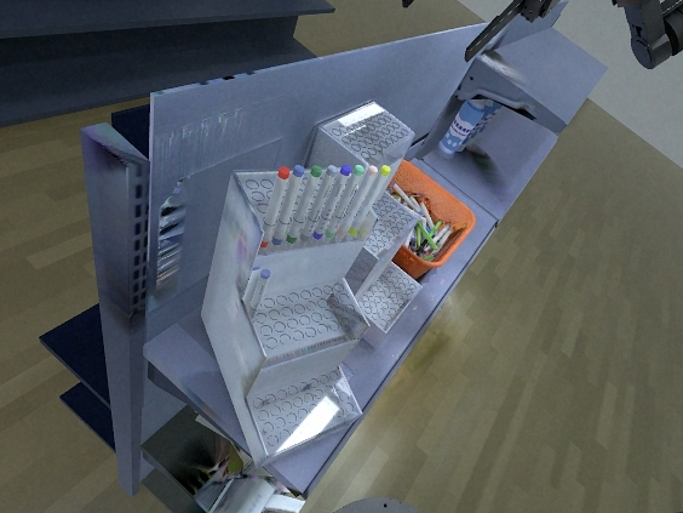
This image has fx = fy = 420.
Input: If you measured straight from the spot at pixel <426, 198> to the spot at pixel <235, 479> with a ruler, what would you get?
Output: About 79 centimeters.
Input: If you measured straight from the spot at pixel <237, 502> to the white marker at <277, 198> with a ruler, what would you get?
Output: About 80 centimeters.
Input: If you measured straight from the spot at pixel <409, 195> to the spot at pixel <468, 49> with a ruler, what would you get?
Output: About 54 centimeters.
